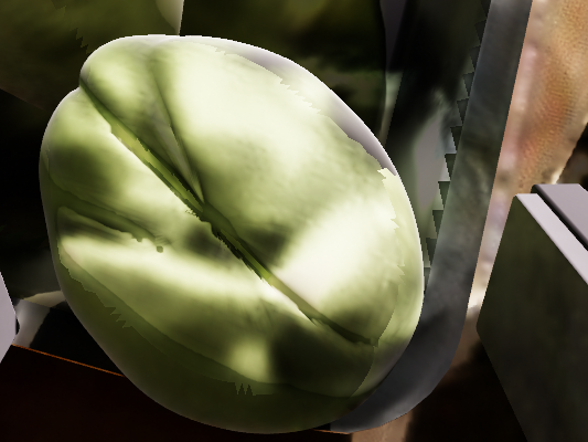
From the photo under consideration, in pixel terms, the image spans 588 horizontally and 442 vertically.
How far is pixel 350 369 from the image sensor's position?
0.230 feet

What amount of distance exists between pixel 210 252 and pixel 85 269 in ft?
0.06

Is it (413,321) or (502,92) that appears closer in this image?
(413,321)

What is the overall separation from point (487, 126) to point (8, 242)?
0.14 metres

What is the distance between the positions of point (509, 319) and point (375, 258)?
2.4cm

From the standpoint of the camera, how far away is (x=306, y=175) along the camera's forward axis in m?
0.07

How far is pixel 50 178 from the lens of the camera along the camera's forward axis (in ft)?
0.24

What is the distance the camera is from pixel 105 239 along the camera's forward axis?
67 millimetres

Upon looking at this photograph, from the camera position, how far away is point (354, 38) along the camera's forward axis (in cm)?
17.7

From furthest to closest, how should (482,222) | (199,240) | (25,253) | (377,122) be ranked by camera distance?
(377,122), (25,253), (482,222), (199,240)

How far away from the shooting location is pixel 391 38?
0.18 m

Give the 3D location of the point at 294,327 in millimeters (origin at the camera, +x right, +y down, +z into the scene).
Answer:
(0, 14, 66)

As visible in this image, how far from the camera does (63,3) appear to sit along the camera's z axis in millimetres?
87

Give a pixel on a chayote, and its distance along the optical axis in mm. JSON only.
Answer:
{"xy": [285, 303], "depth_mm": 66}

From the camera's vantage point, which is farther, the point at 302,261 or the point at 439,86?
the point at 439,86

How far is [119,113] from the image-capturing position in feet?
0.22

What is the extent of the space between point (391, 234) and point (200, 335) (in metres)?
0.03

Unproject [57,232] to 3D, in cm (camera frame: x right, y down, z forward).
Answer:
(-3.4, 0.2, 7.2)
